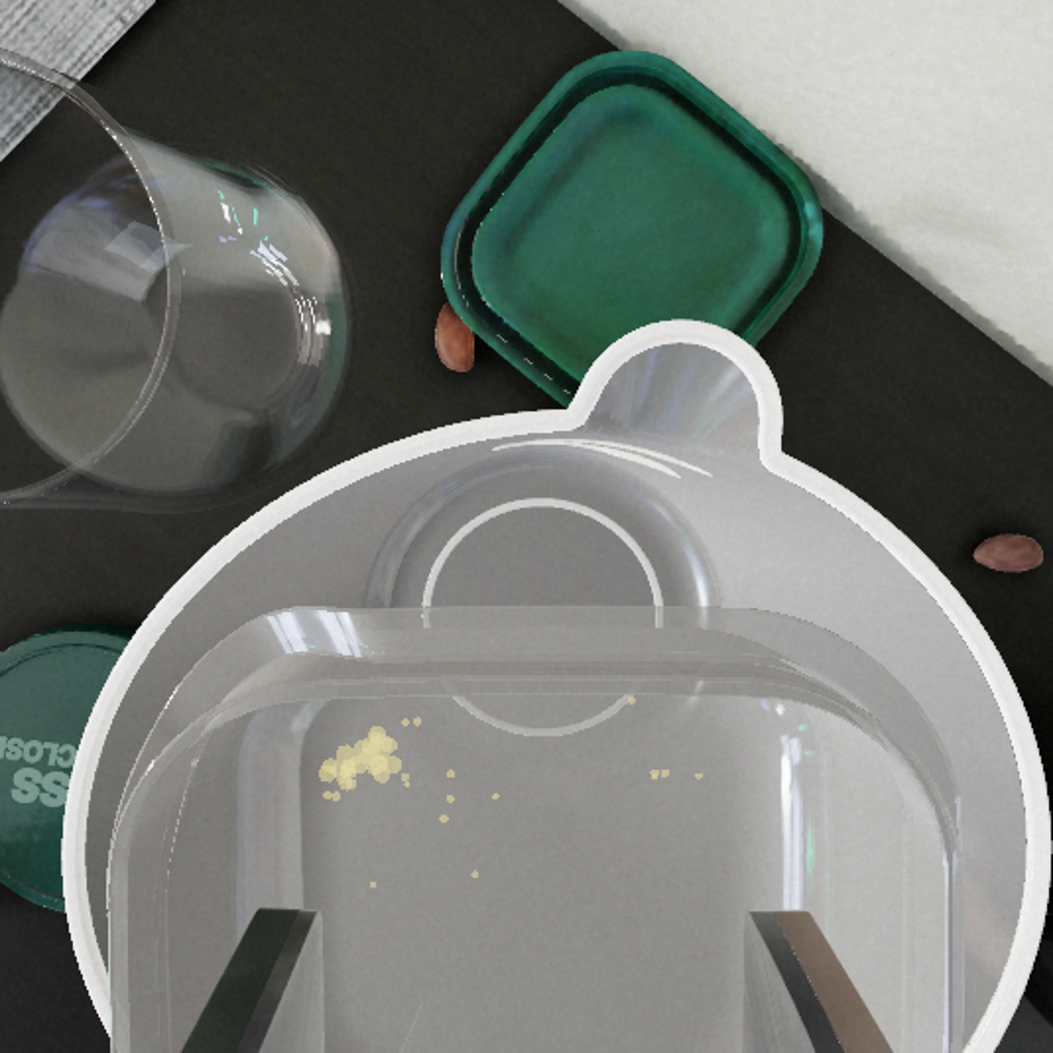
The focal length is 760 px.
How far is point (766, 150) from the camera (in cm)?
20.9
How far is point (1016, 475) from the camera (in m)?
0.220
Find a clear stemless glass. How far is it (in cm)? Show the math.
Pixel: (178, 353)
Opposite edges: (61, 507), (70, 77)
Apparent span = sqrt((70 - 61)**2 + (507 - 77)**2) = 430 px
True span ~ 6.4 cm
Distance = focal length * true span / apparent span = 760 * 6.4 / 430 = 11.3 cm
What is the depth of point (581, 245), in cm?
21.5
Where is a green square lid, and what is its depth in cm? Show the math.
Pixel: (561, 284)
Opposite edges: (523, 373), (739, 114)
Apparent span = sqrt((739 - 523)**2 + (373 - 114)**2) = 337 px
True span ~ 9.2 cm
Distance = focal length * true span / apparent span = 760 * 9.2 / 337 = 20.7 cm
